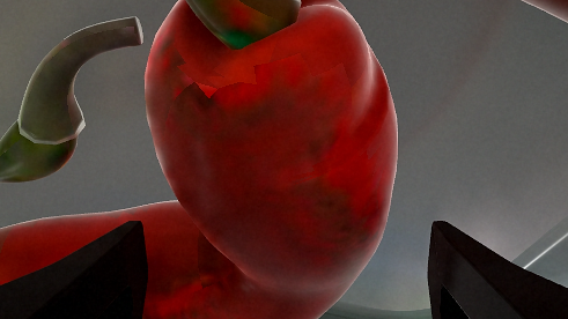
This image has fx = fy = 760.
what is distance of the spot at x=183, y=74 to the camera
approx. 11.5 centimetres
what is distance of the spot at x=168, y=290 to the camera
approx. 16.3 centimetres
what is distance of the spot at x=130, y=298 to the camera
approx. 14.8 centimetres
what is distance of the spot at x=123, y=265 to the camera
approx. 14.0 centimetres
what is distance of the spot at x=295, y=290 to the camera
approx. 14.9 centimetres
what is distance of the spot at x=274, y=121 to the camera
approx. 11.3 centimetres
